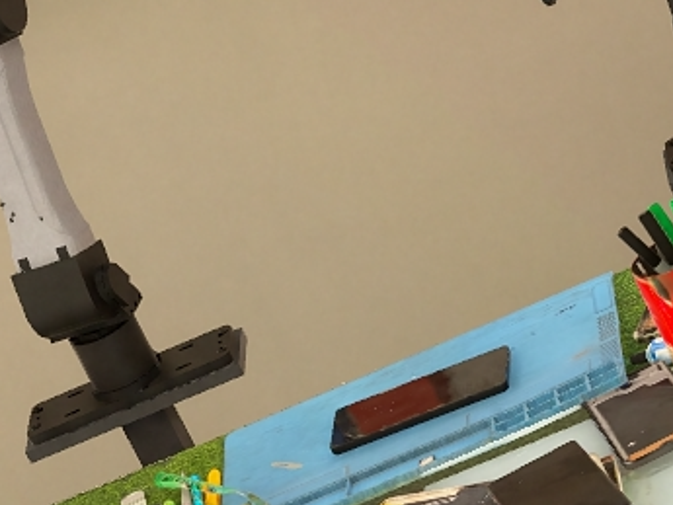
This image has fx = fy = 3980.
How far off is the spot at pixel (186, 392) from whoever took this picture?
Answer: around 3.52 m
Distance of the spot at pixel (219, 336) from the lens?
Answer: around 3.56 m
What distance is the black phone at (375, 408) from the camera at?
Answer: around 3.30 m
From the blue repair mat at (545, 340), how far is the black phone at (375, 408)?
Answer: around 0.15 m
